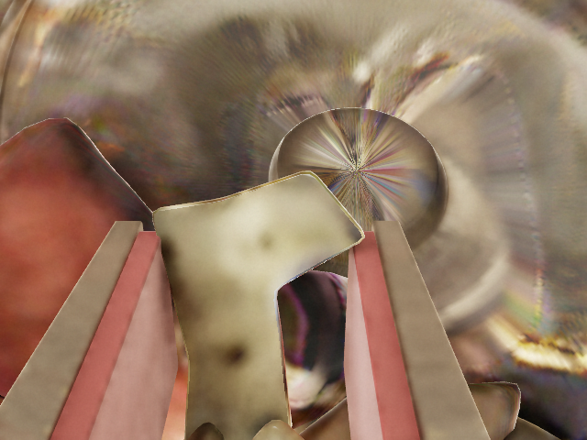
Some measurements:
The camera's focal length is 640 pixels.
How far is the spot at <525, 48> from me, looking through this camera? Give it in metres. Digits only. 0.129
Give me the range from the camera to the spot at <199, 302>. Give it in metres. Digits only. 0.082
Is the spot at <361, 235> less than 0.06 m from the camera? nope
